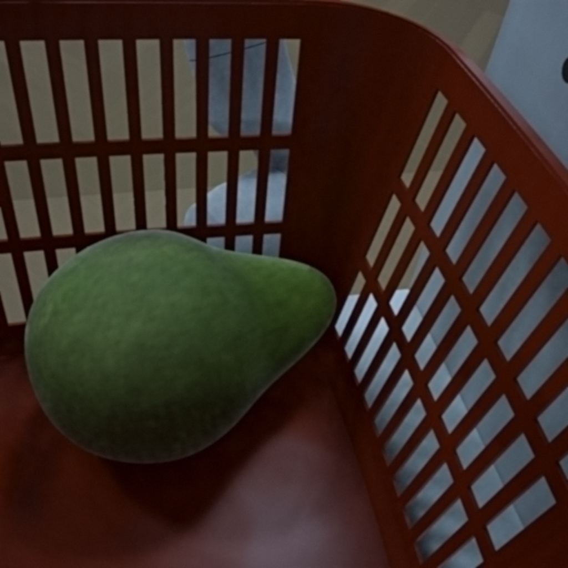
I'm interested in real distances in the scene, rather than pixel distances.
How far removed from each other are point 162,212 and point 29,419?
1.13 metres

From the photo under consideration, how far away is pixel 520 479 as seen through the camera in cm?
14.2

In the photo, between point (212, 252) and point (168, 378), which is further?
point (212, 252)

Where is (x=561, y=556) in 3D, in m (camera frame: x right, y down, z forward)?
(0.052, 0.051, 0.127)

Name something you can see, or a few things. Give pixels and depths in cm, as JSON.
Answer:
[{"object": "green pear", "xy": [171, 309], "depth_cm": 15.9}, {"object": "red plastic basket", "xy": [273, 508], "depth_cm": 19.4}]

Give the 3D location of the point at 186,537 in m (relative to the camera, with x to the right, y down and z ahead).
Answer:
(-0.027, 0.070, 0.185)

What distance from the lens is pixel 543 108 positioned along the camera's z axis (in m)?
0.17

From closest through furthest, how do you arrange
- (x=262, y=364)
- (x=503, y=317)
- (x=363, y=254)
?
1. (x=503, y=317)
2. (x=262, y=364)
3. (x=363, y=254)

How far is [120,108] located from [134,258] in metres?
1.46

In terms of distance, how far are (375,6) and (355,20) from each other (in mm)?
2033

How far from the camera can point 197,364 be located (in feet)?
0.53

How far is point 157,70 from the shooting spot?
5.452 ft

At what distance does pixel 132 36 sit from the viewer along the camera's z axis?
6.79 inches

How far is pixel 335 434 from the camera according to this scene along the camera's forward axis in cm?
21.4

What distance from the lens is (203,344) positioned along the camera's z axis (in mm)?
161

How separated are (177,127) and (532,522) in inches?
57.32

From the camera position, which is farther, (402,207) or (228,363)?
(402,207)

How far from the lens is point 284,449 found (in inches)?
8.18
